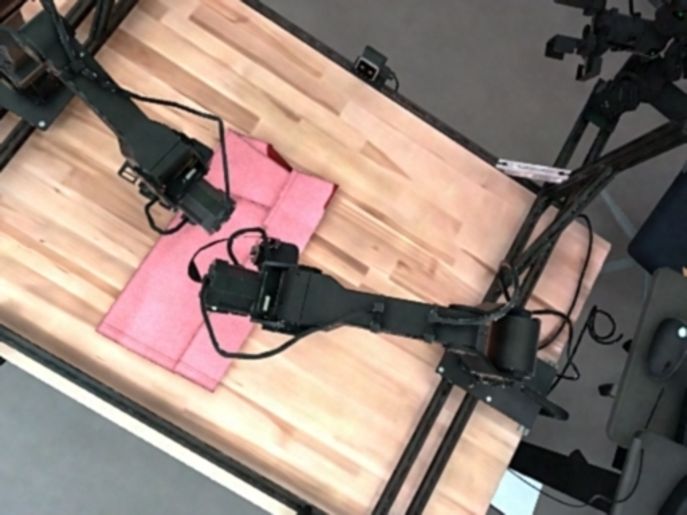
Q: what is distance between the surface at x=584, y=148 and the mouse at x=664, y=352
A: Approx. 1307 mm
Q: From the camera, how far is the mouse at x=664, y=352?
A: Approx. 981 mm
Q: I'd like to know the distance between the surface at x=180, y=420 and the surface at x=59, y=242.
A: Approx. 364 mm
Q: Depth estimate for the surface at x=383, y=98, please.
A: Approx. 1062 mm
